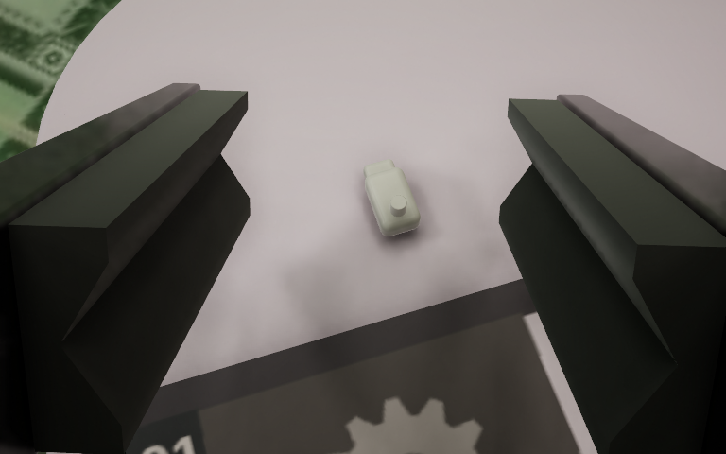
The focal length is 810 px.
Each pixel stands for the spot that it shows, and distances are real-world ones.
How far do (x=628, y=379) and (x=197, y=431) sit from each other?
8.3 centimetres

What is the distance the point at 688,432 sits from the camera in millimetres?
66

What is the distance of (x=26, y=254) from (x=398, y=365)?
84mm

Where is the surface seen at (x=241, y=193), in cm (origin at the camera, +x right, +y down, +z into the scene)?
(-1.9, -0.5, 12.8)

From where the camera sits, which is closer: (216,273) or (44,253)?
(44,253)

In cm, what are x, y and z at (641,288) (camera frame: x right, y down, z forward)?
(2.1, 0.5, 6.2)

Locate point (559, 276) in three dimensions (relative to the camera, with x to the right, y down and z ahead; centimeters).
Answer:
(2.3, 0.6, 9.4)

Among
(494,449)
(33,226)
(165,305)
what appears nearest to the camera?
(33,226)

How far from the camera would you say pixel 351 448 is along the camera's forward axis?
131mm

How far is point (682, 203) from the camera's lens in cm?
7.2

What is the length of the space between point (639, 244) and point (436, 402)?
0.259ft

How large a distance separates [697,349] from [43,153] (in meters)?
0.062

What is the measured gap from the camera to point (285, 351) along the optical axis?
0.138m

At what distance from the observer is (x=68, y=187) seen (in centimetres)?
7.2

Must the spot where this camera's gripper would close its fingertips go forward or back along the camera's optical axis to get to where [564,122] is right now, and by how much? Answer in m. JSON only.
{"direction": "back", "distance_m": 0.022}

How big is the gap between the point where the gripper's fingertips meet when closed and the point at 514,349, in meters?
0.041

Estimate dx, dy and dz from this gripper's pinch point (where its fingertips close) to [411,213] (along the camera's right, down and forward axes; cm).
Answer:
(0.7, 0.9, 1.7)

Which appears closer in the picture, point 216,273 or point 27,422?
point 27,422

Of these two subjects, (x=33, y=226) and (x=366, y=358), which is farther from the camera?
(x=366, y=358)

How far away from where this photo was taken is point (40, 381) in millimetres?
66

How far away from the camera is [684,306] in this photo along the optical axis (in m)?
0.062

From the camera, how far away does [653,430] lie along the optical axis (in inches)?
2.60

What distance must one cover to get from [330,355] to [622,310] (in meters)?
0.070

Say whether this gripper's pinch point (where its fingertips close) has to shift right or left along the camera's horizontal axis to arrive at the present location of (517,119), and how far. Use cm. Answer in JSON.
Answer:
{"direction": "right", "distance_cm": 2.0}

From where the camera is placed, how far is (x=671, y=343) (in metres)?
0.063

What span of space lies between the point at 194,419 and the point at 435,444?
4.0cm

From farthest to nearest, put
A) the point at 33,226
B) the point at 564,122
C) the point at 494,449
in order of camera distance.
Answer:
the point at 494,449, the point at 564,122, the point at 33,226
